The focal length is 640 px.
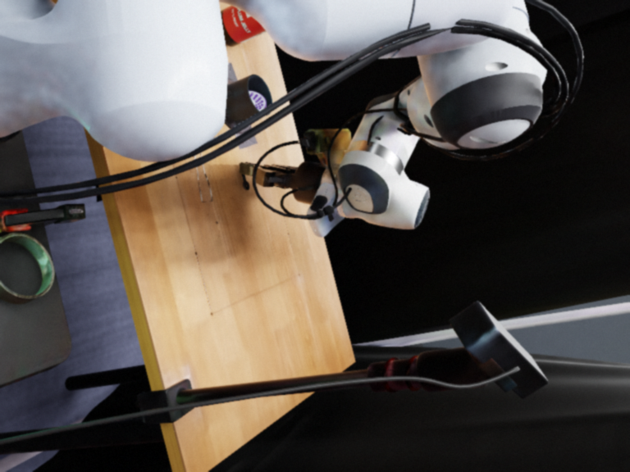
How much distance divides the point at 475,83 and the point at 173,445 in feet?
2.192

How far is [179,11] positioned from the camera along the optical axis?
419 millimetres

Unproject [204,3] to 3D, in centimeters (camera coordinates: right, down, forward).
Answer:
(-7.5, -15.8, 43.8)

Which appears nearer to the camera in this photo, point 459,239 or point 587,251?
point 587,251

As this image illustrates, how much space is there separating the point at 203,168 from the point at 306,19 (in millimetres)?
677

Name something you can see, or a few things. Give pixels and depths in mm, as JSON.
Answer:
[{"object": "wide ring", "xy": [47, 284], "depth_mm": 794}]

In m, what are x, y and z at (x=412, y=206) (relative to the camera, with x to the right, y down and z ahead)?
(0.154, -0.046, 1.019)

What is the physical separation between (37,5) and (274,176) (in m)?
0.641

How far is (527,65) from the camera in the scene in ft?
1.925

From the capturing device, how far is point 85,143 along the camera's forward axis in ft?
6.715

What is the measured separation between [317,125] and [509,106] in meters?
1.106

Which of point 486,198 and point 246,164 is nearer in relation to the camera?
point 246,164

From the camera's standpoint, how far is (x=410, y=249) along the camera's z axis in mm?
1634

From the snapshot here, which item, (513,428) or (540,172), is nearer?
(513,428)

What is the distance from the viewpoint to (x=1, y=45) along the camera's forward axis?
18.03 inches

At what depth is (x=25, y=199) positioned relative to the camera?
0.478 meters

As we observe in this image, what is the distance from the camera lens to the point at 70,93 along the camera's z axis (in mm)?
434

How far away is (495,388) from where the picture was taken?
1242 mm
